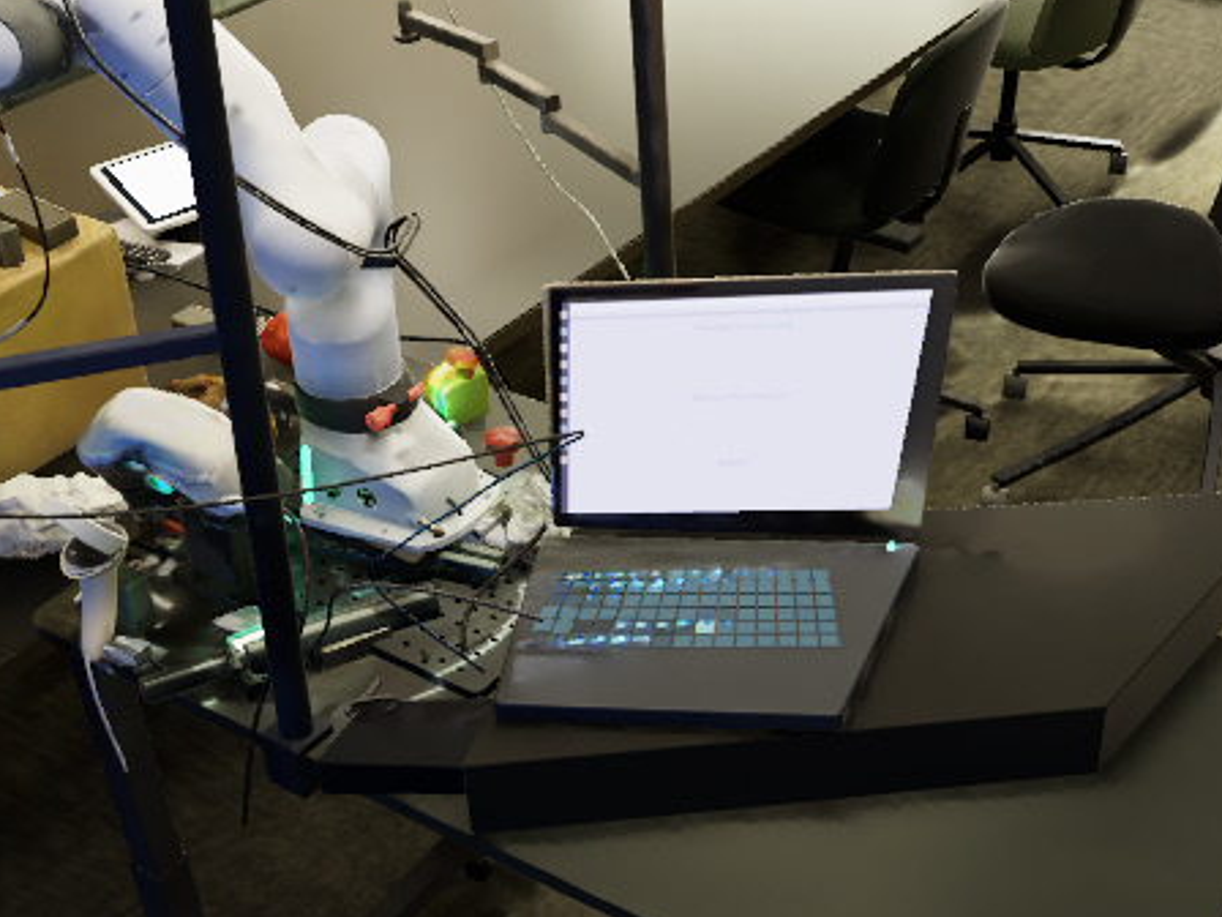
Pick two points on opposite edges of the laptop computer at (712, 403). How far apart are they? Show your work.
True size ≈ 37.2 cm
Edges: (548, 403), (937, 403)
Apparent size = 937 − 548 = 389 px
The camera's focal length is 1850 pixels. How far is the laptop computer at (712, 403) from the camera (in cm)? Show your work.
Depth = focal length × true size / apparent size = 1850 × 37.2 / 389 = 176.9 cm
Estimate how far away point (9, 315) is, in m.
2.275
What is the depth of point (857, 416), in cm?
176.2
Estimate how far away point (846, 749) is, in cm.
165.5
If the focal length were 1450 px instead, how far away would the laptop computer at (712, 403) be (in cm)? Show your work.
Depth = focal length × true size / apparent size = 1450 × 37.2 / 389 = 138.7 cm
